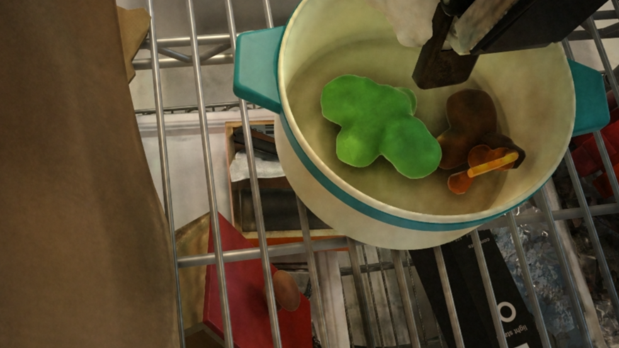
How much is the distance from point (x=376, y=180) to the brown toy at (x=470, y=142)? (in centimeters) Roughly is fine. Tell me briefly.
Looks like 5 centimetres.
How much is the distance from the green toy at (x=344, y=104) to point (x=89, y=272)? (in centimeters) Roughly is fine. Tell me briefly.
Looks like 13 centimetres.
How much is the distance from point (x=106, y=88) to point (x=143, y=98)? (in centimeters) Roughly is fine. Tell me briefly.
Looks like 84 centimetres.
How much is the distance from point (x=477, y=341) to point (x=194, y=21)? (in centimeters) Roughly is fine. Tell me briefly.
Looks like 60 centimetres.
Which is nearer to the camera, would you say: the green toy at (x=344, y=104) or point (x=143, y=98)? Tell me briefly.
The closer one is the green toy at (x=344, y=104).
